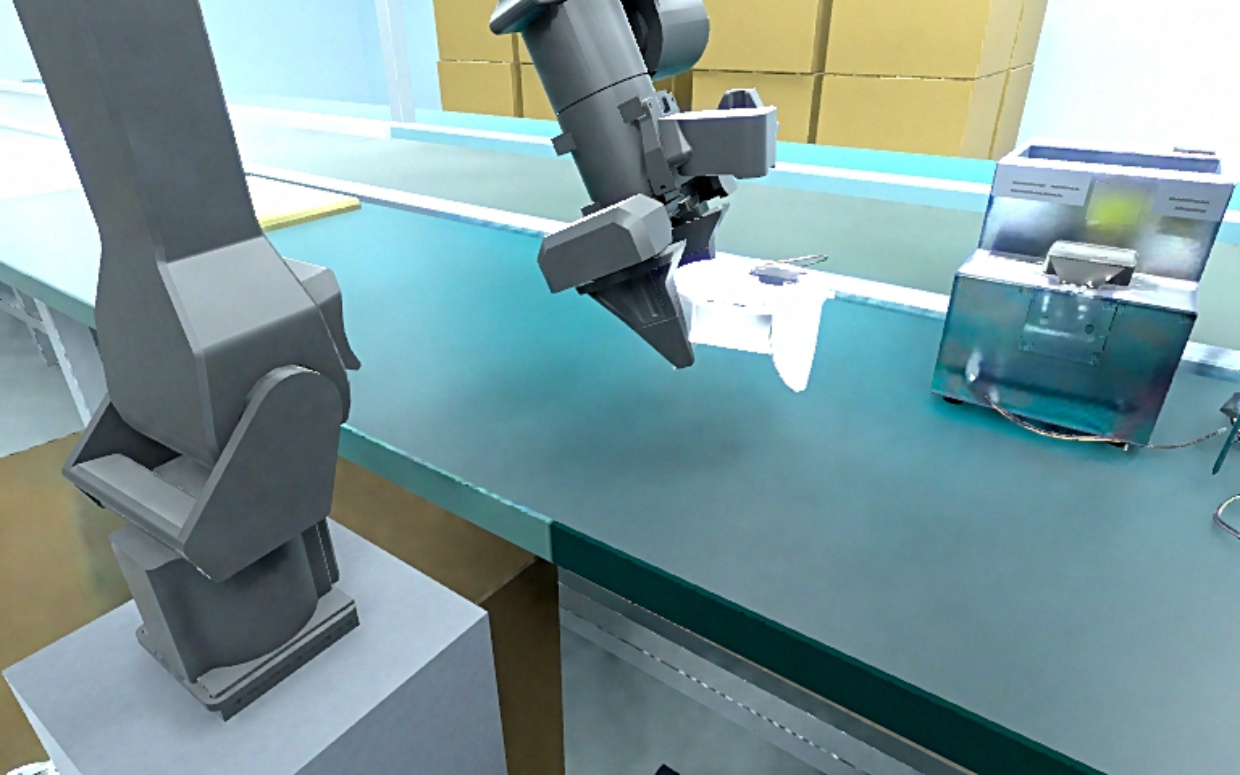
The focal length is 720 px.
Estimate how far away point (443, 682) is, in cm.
31.1
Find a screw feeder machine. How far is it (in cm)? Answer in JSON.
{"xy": [1113, 215], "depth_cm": 44.2}
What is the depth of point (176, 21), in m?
0.211
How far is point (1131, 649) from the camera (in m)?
0.300
